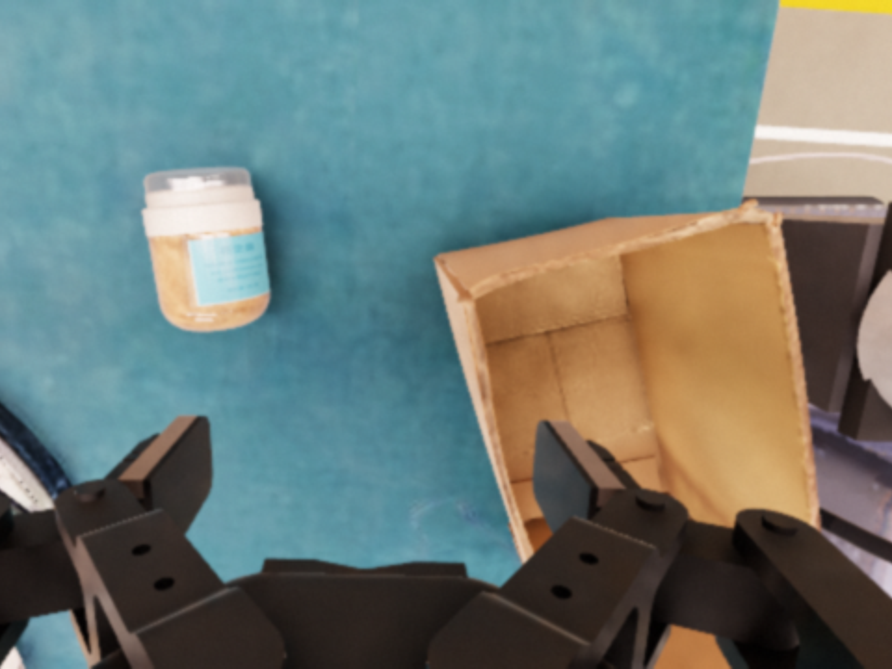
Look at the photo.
lateral correction for point (511, 75) - right
fingertips to point (891, 307) along approach axis - 0.24 meters
sideways alignment to point (495, 307) - right: 0.08 meters
L/R offset from the fingertips to point (891, 307) - right: 0.34 meters
